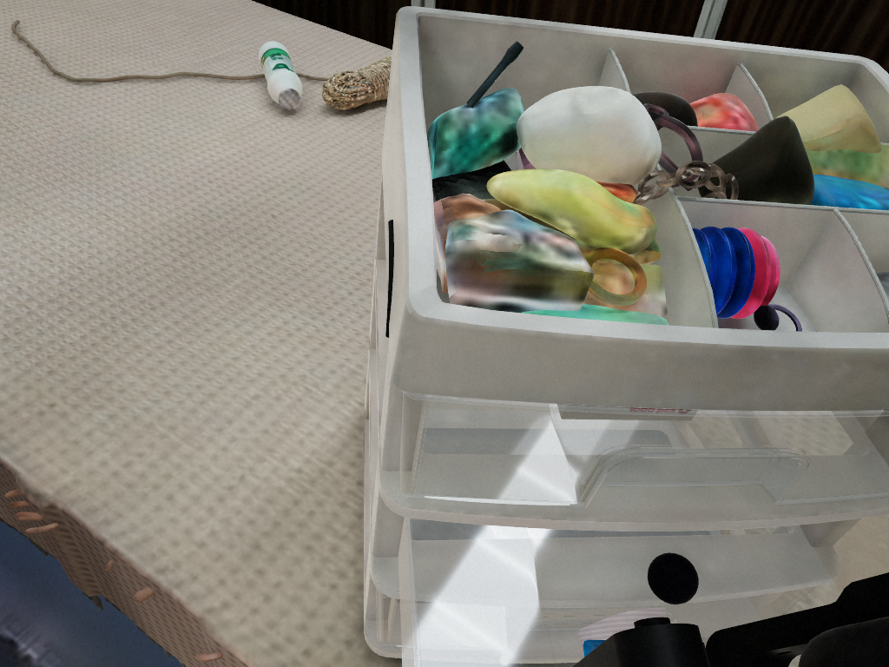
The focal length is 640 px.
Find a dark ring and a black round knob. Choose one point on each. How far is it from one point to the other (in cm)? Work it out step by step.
Dark ring: pixel (772, 320), depth ≈ 20.2 cm
Black round knob: pixel (679, 580), depth ≈ 25.2 cm
Gap in the image plane ≈ 10.3 cm
Depth gap = 25.2 - 20.2 = 5.0 cm
Straight-line distance = sqrt(gap in the image plane^2 + depth gap^2) = sqrt(10.3^2 + 5.0^2) = 11.4 cm
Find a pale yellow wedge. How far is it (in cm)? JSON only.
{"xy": [848, 122], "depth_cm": 23.7}
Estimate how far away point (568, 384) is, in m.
0.181
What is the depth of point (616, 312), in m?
0.185
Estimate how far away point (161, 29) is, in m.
0.840
